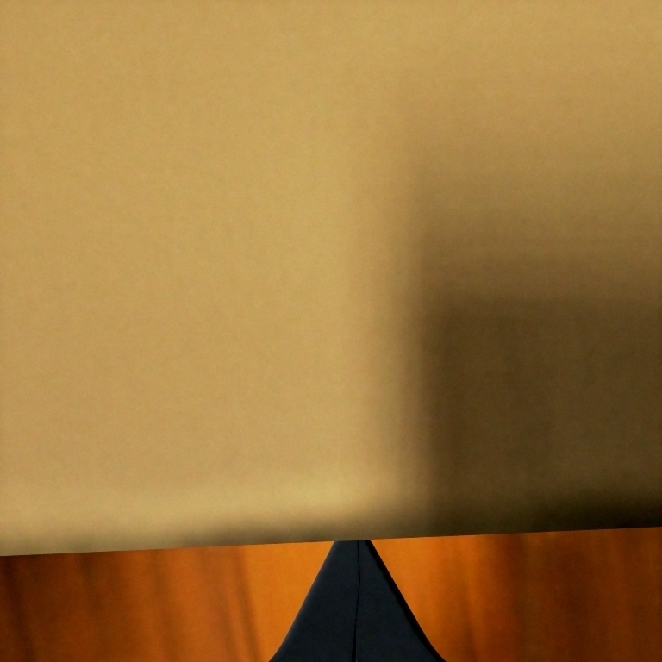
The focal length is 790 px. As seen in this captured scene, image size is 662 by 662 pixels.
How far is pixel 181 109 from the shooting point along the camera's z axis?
0.208 ft

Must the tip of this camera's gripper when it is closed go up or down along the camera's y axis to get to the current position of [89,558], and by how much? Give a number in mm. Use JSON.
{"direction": "down", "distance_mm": 28}

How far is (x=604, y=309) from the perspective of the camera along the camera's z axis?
0.228ft

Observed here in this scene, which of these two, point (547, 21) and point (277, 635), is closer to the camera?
point (547, 21)

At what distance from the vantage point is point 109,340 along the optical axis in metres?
0.06

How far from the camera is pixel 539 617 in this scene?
0.24 m

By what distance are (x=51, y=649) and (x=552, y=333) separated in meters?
0.20

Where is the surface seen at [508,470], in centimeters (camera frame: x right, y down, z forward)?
(1.5, 1.2, 6.8)

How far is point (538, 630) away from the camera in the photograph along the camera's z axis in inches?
9.47

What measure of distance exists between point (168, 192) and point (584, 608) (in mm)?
224

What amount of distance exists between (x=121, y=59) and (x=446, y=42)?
0.03 m

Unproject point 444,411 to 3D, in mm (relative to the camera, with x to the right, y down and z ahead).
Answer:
(10, 7, 67)

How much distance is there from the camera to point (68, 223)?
0.06 meters

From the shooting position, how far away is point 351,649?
0.251 ft

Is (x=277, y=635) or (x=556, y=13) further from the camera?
(x=277, y=635)

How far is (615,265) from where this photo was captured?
0.229 ft

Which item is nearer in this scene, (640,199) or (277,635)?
(640,199)

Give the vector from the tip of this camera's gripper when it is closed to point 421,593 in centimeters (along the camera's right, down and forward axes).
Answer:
(2.3, 4.4, 11.9)

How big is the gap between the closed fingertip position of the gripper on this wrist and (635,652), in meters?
0.17

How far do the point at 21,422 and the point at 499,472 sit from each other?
39 mm

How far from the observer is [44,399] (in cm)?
6.1

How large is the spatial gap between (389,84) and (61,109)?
27 mm

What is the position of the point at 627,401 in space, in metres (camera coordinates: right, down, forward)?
(0.026, 0.006, 0.070)

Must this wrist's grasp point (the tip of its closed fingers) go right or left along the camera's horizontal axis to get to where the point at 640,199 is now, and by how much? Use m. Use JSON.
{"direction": "right", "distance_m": 0.024}
